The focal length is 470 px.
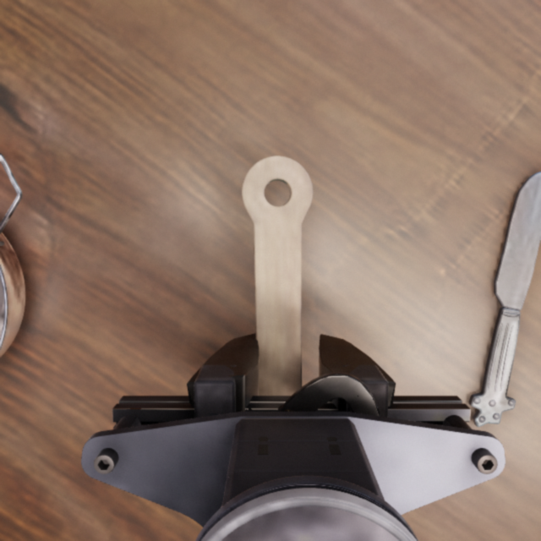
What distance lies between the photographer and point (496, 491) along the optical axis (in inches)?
8.92

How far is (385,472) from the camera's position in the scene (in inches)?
4.50

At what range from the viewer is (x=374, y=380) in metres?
0.127

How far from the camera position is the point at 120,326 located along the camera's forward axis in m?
0.219

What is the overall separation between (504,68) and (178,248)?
16.6 centimetres

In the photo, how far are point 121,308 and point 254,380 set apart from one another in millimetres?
100

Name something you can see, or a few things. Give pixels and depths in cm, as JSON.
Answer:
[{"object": "grey knife", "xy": [505, 339], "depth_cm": 21.3}, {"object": "wooden slotted spatula", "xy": [275, 328], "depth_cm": 16.9}]

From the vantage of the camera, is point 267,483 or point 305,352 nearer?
point 267,483

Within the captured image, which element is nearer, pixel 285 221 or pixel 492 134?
pixel 285 221

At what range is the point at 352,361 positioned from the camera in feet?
0.477

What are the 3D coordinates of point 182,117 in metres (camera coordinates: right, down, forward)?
(-0.039, -0.068, 0.208)

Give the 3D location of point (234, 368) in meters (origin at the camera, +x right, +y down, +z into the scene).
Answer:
(-0.011, 0.029, 0.137)

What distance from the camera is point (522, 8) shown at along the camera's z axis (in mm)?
203

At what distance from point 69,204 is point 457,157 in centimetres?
17.7

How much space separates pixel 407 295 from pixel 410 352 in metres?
0.027

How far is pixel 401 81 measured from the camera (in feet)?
0.677

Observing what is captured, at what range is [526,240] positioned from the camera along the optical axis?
0.210 meters

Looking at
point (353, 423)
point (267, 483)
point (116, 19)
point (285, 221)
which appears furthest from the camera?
point (116, 19)
